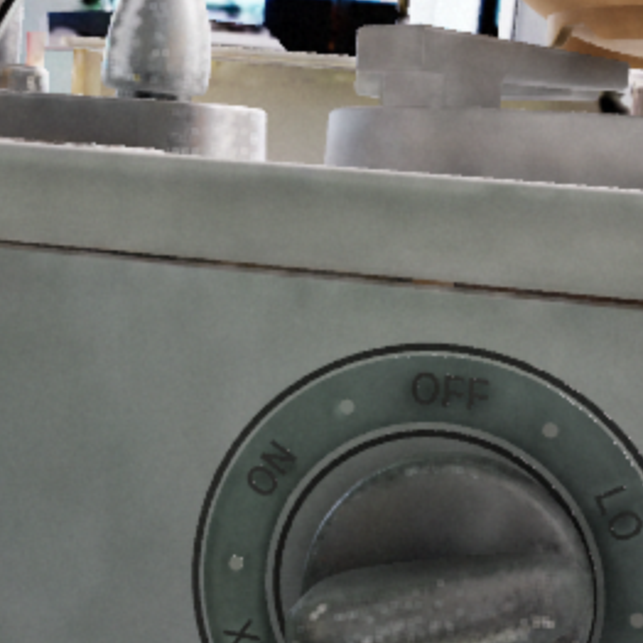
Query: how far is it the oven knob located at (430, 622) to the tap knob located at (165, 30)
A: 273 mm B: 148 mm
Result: A
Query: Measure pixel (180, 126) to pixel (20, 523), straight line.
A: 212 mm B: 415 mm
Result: A
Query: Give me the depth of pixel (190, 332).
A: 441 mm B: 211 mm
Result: B
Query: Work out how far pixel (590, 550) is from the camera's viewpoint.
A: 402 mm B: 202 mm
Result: B
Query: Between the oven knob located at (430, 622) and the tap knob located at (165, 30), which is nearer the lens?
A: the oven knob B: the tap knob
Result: A
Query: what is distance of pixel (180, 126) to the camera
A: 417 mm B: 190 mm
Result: A
